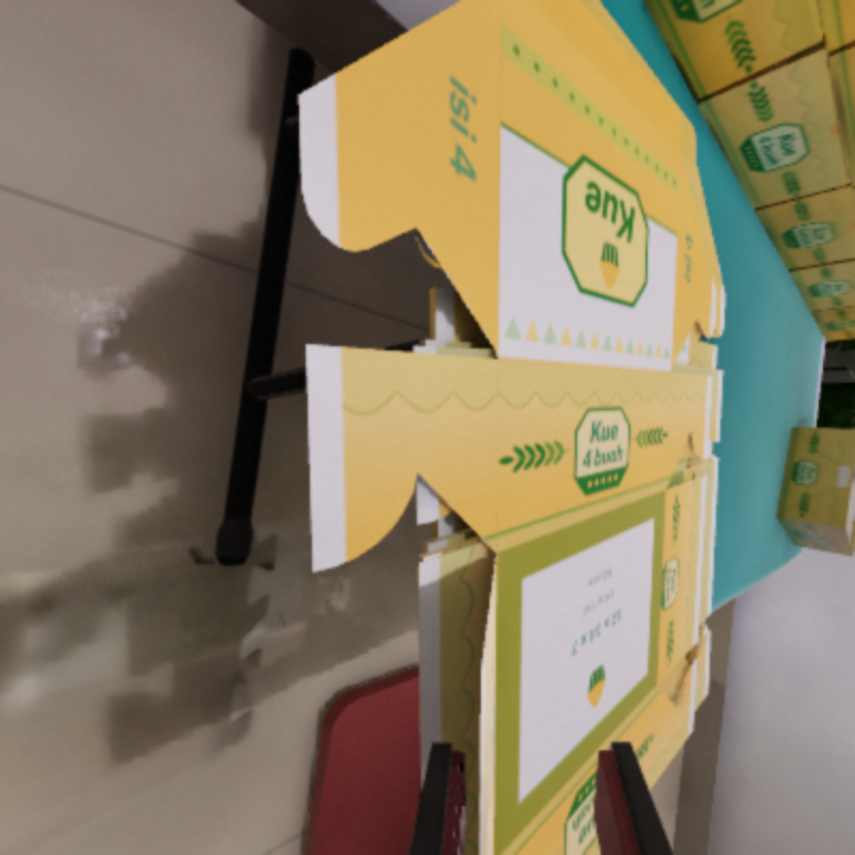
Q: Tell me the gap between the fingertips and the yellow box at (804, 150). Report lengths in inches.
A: My estimate: 16.0 in.
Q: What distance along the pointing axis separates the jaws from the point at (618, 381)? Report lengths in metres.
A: Estimated 0.129 m.
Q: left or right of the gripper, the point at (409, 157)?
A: left
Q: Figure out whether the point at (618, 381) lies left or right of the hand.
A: Right.
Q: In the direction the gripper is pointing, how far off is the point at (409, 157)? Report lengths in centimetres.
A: Approximately 5.8 cm.
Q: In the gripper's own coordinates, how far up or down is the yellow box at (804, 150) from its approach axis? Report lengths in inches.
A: Go 8.4 in up.
